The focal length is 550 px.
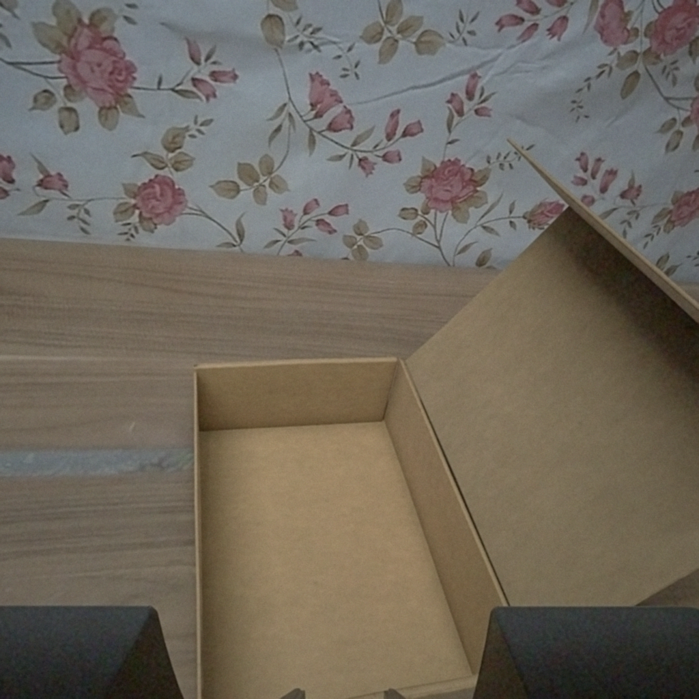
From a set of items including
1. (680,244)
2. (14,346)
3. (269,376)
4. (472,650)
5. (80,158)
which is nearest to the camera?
(472,650)

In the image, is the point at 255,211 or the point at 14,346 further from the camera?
the point at 255,211

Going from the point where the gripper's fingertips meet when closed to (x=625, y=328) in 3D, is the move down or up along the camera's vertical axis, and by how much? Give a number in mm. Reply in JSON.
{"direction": "up", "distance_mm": 100}

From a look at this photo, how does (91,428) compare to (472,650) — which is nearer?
(472,650)

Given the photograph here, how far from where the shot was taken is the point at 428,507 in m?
0.338

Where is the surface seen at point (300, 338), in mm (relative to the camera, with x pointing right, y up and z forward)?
(-43, 9, 480)

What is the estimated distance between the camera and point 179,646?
279mm

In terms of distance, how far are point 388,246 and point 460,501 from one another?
0.368m

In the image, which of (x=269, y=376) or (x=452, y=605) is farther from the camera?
(x=269, y=376)

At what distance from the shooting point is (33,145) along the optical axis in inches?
18.55

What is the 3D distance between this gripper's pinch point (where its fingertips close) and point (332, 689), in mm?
154

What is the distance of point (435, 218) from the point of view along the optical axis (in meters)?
0.592

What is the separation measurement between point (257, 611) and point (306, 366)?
0.147 m

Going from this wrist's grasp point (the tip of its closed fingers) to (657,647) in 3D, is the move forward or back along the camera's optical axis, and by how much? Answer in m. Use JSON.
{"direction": "back", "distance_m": 0.098}

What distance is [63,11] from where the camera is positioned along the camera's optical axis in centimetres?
41.3

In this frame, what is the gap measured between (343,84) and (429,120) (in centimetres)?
9.0

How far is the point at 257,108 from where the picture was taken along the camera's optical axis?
485mm

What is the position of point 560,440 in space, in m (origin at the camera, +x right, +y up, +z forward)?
(0.102, -0.044, 0.267)

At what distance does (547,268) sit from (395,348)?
196 mm

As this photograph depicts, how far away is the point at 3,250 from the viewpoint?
51.0 centimetres

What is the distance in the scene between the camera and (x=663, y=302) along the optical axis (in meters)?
0.254

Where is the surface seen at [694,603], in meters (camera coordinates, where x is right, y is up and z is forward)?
(0.215, -0.158, 0.344)

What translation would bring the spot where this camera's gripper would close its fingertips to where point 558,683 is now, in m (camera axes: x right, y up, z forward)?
(0.016, 0.066, -0.101)

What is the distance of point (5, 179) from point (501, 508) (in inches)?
19.39

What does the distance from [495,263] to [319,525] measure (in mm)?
415

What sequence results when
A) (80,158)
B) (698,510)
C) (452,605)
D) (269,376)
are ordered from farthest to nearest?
(80,158)
(269,376)
(452,605)
(698,510)

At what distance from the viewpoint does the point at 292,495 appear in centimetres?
35.3
